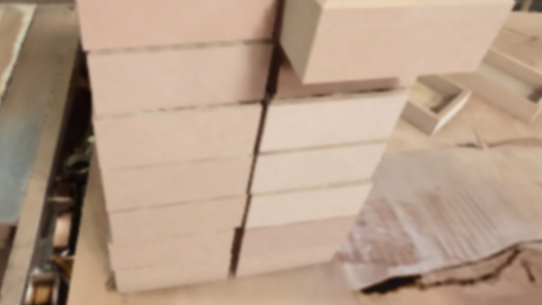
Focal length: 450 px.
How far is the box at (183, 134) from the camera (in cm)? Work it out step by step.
True size ≈ 13.0 cm
Edges: (94, 133), (257, 135)
Apparent size = √((257 − 94)² + (135 − 133)²) = 163 px
Distance from the camera = focal length × true size / apparent size = 450 × 13.0 / 163 = 35.9 cm
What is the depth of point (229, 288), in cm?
54.5
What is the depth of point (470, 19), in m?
0.28
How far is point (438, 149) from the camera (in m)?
0.76
